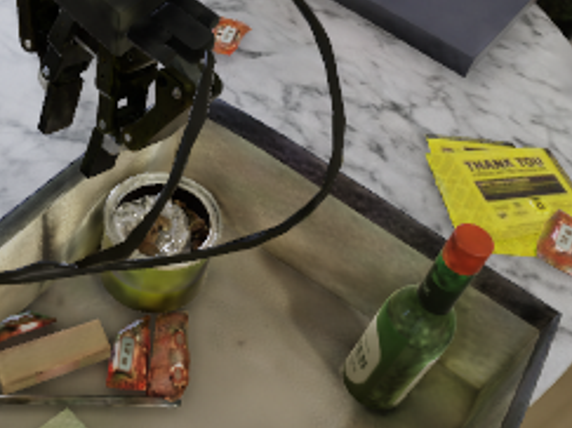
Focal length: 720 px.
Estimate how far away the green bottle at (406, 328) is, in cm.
44.5
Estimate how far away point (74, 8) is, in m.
0.239
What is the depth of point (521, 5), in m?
0.911
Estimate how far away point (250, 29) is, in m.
0.809
